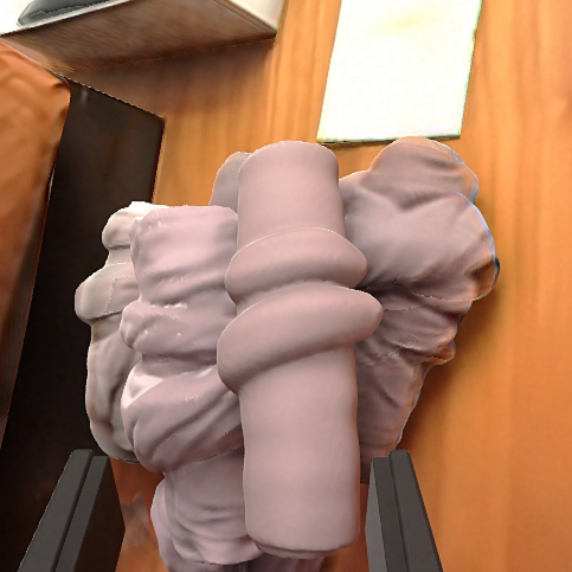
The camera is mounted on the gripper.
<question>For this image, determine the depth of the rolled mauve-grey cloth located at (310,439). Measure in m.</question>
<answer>0.165 metres</answer>
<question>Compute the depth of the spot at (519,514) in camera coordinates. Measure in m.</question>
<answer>0.194 metres</answer>
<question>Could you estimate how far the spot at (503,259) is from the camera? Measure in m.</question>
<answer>0.211 metres</answer>
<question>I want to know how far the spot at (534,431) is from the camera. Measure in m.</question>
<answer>0.195 metres</answer>
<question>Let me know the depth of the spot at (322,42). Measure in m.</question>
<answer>0.289 metres</answer>
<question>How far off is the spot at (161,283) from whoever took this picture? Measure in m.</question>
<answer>0.205 metres</answer>
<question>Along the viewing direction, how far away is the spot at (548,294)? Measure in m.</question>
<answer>0.199 metres</answer>
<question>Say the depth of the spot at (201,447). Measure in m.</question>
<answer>0.198 metres</answer>
